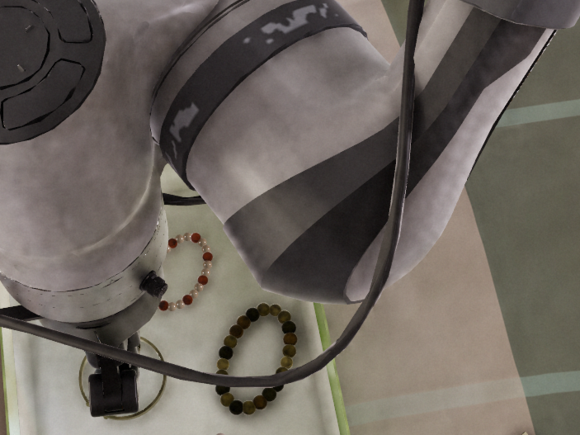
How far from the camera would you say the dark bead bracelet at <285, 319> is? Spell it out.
seven hundred twelve millimetres
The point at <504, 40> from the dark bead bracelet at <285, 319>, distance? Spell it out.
three hundred ninety-three millimetres
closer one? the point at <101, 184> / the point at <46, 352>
the point at <101, 184>
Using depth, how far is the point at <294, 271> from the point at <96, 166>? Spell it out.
eighty-four millimetres
